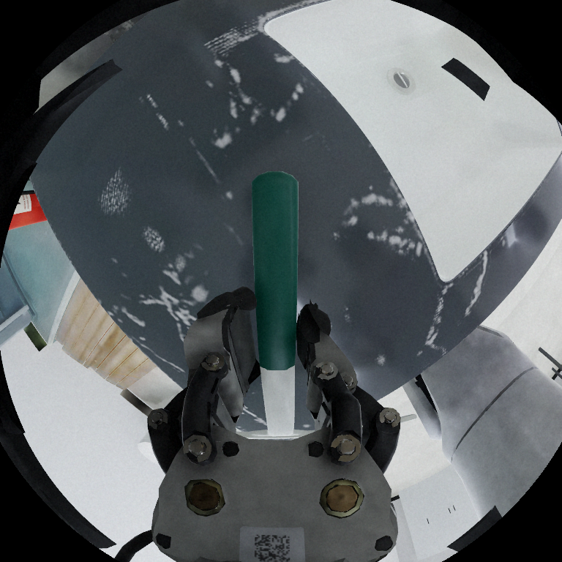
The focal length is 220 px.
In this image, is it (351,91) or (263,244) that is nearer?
(263,244)

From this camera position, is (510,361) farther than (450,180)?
No

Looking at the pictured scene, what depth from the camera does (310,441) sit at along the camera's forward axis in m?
0.056

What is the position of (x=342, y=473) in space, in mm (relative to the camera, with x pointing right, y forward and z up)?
(18, 46, -56)

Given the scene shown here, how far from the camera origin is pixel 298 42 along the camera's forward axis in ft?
0.461

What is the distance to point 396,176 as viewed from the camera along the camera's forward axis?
0.944 ft

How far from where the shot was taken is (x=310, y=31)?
12.7 cm

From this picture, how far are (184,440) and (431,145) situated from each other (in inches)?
17.64

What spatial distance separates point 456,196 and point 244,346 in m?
0.377

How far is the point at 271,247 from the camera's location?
0.098 meters

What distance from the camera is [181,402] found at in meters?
0.077

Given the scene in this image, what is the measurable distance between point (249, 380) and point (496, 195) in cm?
37.6

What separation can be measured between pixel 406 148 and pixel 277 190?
0.321 meters

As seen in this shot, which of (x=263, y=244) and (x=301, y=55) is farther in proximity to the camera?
(x=301, y=55)

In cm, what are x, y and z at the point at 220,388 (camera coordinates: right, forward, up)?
(-2.3, 7.8, -4.2)

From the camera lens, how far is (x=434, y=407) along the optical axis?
0.284m

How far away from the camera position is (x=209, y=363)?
0.073 metres

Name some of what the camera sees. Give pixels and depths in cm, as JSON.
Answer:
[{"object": "squeegee", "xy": [278, 228], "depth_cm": 9.6}]
